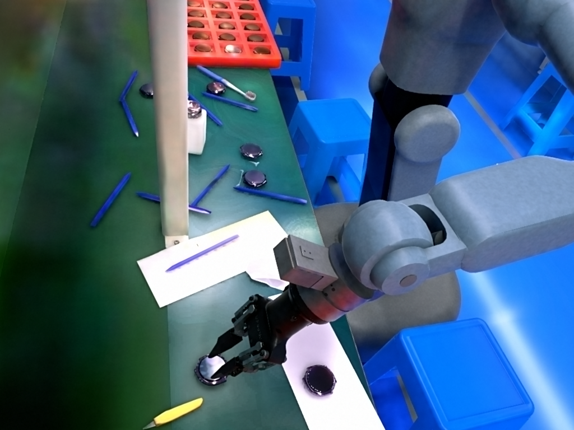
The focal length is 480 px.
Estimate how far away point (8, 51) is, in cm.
117.2
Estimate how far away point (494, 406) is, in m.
1.07
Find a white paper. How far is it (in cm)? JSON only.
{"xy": [232, 257], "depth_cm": 85.1}
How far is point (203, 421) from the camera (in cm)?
65.4
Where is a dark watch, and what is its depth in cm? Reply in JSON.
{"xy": [249, 149], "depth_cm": 104.5}
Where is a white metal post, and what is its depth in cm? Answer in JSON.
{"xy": [165, 46], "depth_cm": 60.0}
